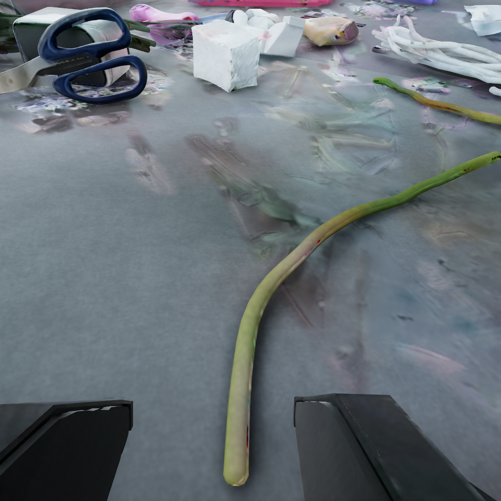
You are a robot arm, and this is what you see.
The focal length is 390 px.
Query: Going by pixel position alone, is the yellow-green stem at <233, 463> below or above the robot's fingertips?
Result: Below.
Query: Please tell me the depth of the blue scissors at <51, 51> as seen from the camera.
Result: About 0.324 m.
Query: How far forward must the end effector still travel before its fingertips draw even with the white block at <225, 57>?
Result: About 0.290 m.
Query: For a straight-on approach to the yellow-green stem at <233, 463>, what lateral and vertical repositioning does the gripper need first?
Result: Right 0.001 m; down 0.028 m.
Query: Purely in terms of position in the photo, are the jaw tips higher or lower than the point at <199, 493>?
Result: Higher.
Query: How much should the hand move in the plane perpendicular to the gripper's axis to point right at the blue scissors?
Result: Left 0.158 m; up 0.186 m.
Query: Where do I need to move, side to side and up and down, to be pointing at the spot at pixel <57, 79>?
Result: Left 0.154 m; up 0.163 m.
